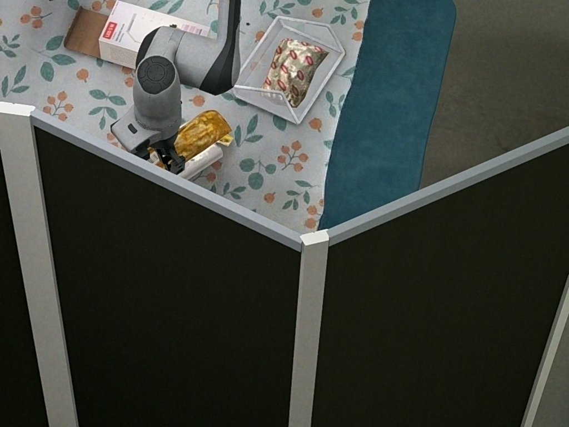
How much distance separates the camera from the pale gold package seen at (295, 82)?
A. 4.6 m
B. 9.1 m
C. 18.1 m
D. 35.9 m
A.
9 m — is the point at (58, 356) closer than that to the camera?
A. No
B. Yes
B.
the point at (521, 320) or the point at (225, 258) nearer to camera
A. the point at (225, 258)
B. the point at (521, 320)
A.
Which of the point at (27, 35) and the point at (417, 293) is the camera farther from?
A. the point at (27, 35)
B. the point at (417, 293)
A.
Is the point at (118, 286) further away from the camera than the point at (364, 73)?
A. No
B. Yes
A.
